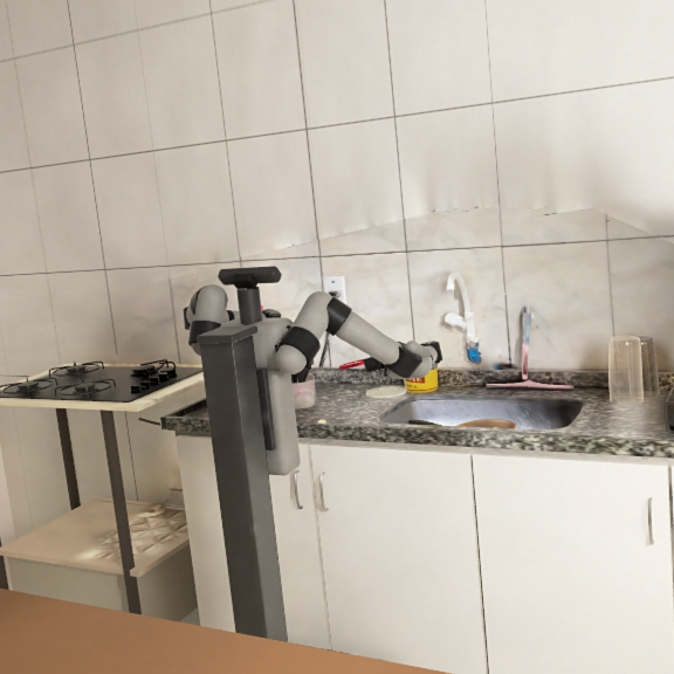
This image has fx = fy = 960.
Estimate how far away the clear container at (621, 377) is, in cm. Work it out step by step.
True size ≈ 19.1 cm
Edges: (626, 336), (626, 404)
Apparent size = 404 - 336 = 68 px
Distance from the camera = focal length · true size / apparent size = 960 · 19.1 / 68 = 269.6 cm
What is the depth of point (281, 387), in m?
2.510
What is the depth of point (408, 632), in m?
2.770
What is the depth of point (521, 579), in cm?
255.3
